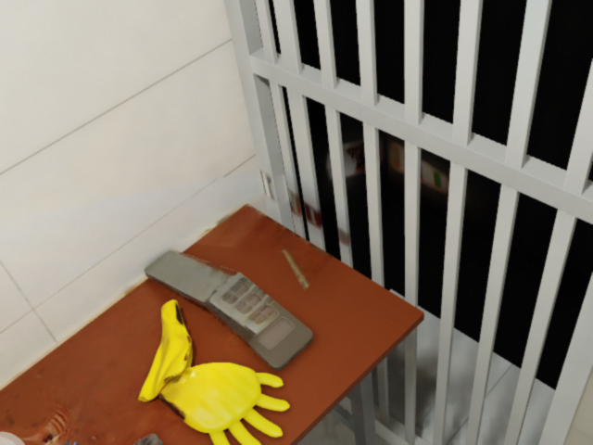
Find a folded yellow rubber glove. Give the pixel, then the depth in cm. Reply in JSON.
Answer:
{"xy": [180, 357], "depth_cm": 116.6}

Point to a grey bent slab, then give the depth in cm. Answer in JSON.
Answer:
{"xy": [208, 289], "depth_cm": 126.8}

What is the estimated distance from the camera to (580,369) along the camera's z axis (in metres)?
1.112

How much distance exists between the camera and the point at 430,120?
1061mm

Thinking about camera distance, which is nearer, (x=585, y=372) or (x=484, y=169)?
(x=484, y=169)

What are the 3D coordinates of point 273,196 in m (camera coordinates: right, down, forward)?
(-0.056, -0.065, 1.563)

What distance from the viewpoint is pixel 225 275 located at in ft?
4.227

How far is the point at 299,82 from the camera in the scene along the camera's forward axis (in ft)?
3.989

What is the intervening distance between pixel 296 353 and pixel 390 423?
2.772 feet

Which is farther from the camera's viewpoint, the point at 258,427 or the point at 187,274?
the point at 187,274

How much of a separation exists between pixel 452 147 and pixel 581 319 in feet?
1.149

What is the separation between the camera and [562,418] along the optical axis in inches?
48.60

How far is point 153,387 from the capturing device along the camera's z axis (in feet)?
3.846

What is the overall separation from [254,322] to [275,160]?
1.407 feet

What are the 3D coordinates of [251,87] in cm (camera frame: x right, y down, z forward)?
(-9.5, -28.5, 134.8)

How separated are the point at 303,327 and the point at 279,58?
20.84 inches

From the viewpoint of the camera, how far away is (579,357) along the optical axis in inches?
43.12

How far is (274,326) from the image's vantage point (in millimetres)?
1227

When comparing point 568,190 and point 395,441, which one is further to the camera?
point 395,441
